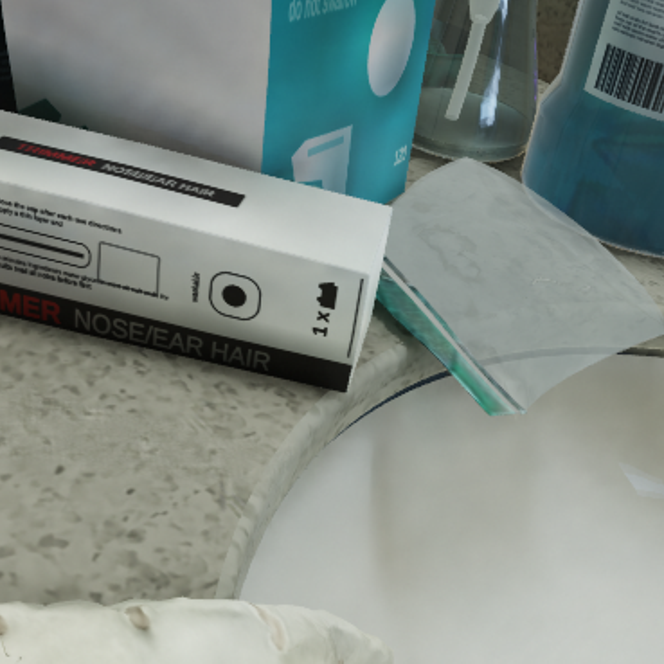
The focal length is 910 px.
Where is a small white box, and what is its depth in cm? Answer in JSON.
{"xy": [236, 272], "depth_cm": 24.4}
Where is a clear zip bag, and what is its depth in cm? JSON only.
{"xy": [481, 303], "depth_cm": 30.5}
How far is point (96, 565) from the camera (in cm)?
19.6
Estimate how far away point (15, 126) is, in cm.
26.5
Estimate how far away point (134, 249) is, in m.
0.244
